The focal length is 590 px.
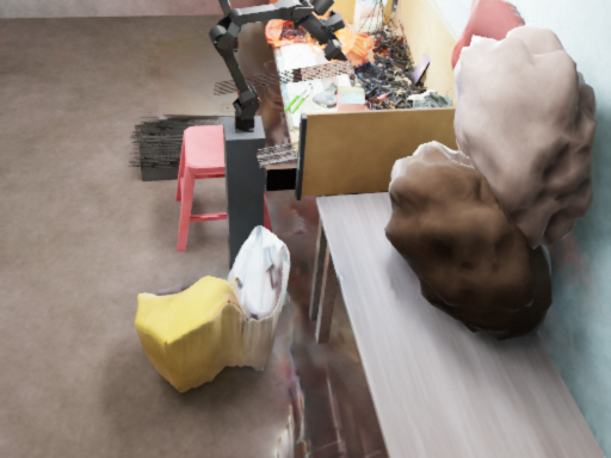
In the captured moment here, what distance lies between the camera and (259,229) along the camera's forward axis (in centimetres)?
223.8

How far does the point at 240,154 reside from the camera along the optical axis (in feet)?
6.940

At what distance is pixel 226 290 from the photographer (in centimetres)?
195.4

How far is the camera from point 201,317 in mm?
1895

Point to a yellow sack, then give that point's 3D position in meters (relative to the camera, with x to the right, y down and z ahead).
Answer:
(168, 326), at (-0.444, 0.316, 1.917)

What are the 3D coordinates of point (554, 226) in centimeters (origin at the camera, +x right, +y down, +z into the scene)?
(57.0, -0.7, 134.9)

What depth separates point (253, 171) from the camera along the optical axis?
7.150 ft

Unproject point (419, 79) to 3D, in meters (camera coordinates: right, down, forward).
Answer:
(0.465, -0.611, 2.402)

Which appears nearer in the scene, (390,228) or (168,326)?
(390,228)

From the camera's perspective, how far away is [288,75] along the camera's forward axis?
7.834 feet

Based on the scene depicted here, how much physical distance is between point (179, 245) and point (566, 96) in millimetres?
1868

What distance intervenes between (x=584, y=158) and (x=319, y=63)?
1.441 meters

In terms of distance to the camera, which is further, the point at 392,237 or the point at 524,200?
the point at 392,237

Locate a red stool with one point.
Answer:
(205, 161)

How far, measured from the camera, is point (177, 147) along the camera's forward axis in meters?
3.049

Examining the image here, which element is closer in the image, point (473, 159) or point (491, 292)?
point (491, 292)

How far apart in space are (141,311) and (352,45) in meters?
1.345

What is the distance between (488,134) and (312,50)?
1.324m

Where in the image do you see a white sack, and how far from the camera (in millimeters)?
[258,301], 2120 millimeters

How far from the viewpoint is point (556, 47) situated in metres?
1.307

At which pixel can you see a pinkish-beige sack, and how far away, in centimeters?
(510, 143), 135.8 centimeters
